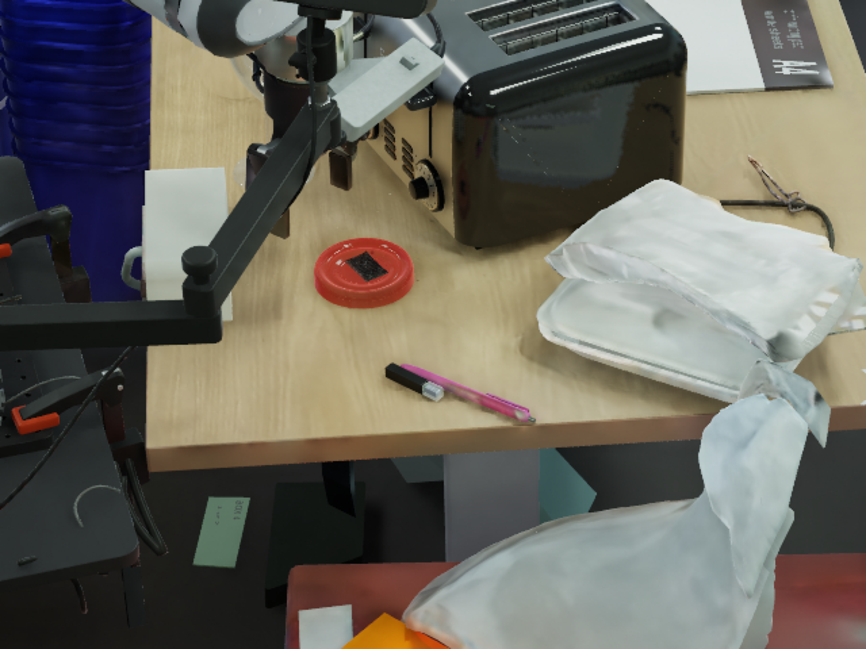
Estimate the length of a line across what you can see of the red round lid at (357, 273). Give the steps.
Real size: about 9.2 cm
Edge pixels: (313, 273), (413, 273)
Apparent size = 413 - 313 = 100 px
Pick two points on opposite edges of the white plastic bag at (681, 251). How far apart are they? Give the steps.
Real size: about 24.5 cm
Edge pixels: (594, 216), (840, 316)
Apparent size = sqrt((840 - 594)^2 + (316 - 216)^2) = 266 px
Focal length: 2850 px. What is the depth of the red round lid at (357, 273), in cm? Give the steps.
Depth = focal length * real size / apparent size = 2850 * 9.2 / 100 = 262.2 cm
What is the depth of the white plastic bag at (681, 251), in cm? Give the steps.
Depth = focal length * real size / apparent size = 2850 * 24.5 / 266 = 262.5 cm
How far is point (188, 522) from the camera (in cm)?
352.1
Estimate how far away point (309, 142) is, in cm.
203.1
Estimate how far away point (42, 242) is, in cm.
266.1
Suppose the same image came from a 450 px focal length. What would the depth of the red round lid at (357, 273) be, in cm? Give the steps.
Depth = focal length * real size / apparent size = 450 * 9.2 / 100 = 41.4 cm
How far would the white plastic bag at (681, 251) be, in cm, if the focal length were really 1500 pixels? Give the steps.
Depth = focal length * real size / apparent size = 1500 * 24.5 / 266 = 138.2 cm
